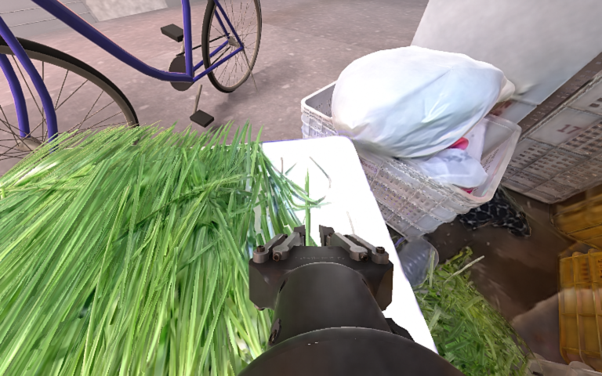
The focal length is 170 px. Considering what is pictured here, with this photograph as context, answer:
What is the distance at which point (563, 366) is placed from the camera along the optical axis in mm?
330

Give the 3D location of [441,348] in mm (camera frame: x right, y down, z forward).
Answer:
(309, 354, 383)

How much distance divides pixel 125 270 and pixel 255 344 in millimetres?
150

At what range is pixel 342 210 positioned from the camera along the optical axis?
0.299 m

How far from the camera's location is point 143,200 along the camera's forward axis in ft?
0.749

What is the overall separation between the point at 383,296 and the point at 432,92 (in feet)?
1.222

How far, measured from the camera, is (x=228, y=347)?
0.176m

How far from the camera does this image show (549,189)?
0.693 metres

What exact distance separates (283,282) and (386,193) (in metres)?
0.582

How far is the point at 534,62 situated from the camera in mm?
501

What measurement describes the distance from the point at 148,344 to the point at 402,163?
1.841 feet

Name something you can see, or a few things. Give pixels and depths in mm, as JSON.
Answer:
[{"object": "white plastic crate", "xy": [495, 164], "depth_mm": 500}, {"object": "white plastic bag", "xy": [445, 131], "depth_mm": 342}, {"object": "long green leaf", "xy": [270, 205], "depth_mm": 290}]

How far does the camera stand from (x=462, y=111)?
0.316m

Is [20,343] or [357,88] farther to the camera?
[357,88]

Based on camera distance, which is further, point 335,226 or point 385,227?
point 335,226

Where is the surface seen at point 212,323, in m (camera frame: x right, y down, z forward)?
(-0.086, 0.132, 0.170)

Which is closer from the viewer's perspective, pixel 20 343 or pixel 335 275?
pixel 335 275

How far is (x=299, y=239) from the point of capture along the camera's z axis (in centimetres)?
15.4
